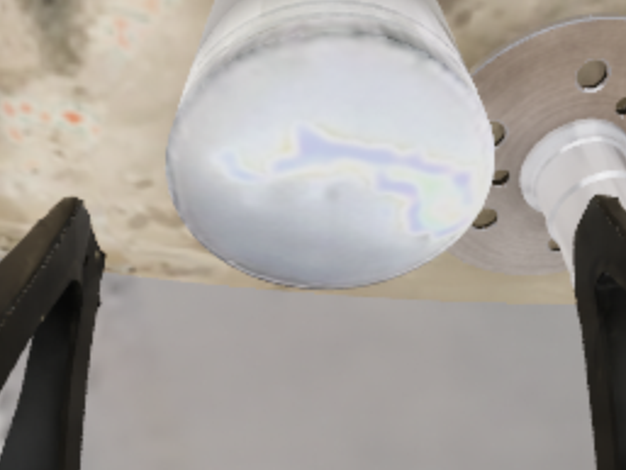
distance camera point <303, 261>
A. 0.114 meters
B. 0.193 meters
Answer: A
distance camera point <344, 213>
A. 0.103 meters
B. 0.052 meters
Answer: A
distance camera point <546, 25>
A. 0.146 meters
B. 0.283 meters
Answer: A
